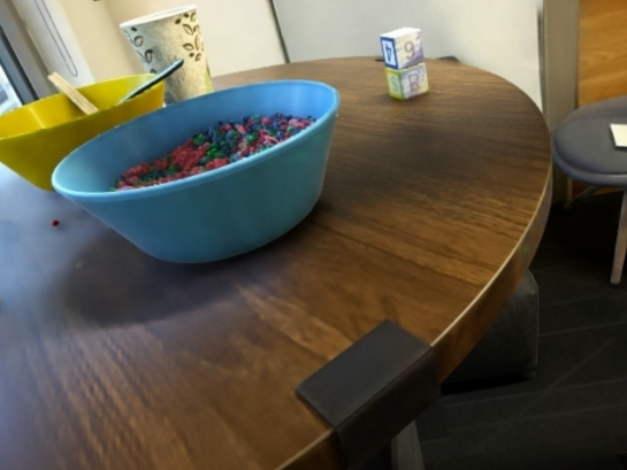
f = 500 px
Let me know the depth of the cream spoon near (74, 97).
[a] 111 centimetres [b] 56 centimetres
b
distance camera the block near (414, 85)
[a] 90 centimetres [b] 48 centimetres
b
I want the depth gap: how far behind the blue bowl near (177, 209) is point (140, 1)?
[a] 308 centimetres [b] 159 centimetres [c] 82 centimetres [d] 596 centimetres
b
